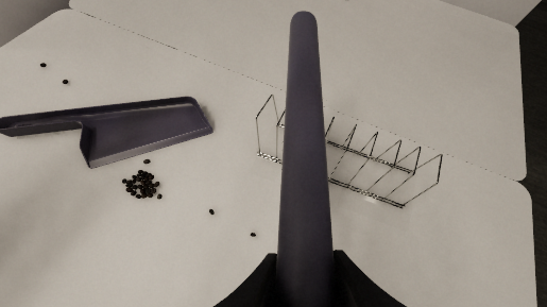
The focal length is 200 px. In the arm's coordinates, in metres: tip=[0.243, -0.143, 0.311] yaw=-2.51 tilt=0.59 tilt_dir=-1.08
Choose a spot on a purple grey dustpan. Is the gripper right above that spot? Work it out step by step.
Purple grey dustpan: at (181, 115)
Where the gripper would land: (290, 260)
Gap right in the picture ≈ -0.237 m
Gap up in the picture ≈ 0.275 m
Picture right, in the arm's axes = (cos(yaw), sin(yaw)) = (cos(-2.51), sin(-2.51)) = (-0.807, -0.590)
Picture up, in the arm's axes = (-sin(yaw), cos(yaw)) = (0.590, -0.807)
Move = gap right × picture right + gap up × picture up = -0.237 × (-0.807, -0.590) + 0.275 × (0.590, -0.807) = (0.354, -0.082) m
Goal = tip + move = (0.243, -0.143) + (0.354, -0.082) = (0.597, -0.225) m
Distance to move = √(0.354² + (-0.082)²) = 0.363 m
Lined up (within 0.02 m)? 0.363 ≥ 0.02, so no
